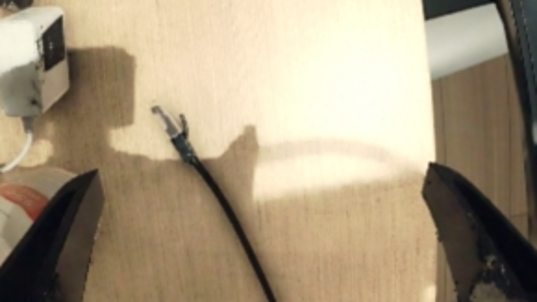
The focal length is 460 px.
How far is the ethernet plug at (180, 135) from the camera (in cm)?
27.3
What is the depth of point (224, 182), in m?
0.286
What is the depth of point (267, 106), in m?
0.278
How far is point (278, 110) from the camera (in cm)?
27.9
